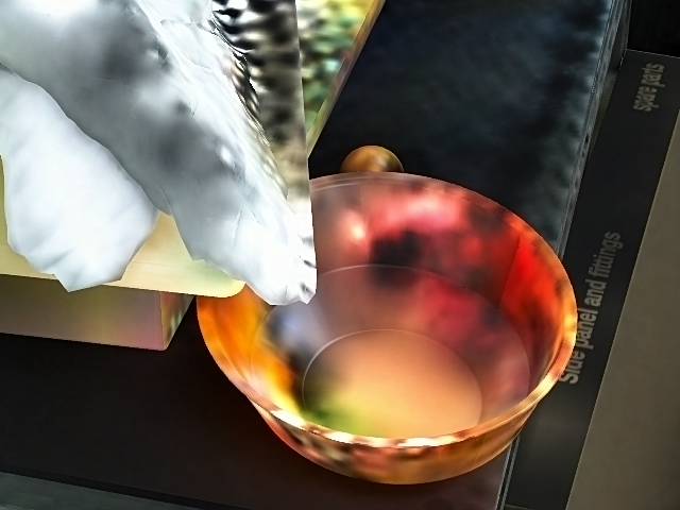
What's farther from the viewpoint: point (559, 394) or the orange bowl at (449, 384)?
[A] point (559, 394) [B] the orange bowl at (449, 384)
[A] point (559, 394)
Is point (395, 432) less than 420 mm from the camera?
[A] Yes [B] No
[B] No
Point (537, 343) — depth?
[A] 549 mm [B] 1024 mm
[B] 1024 mm
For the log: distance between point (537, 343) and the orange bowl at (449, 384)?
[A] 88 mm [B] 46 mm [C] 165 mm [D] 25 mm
[B] 46 mm
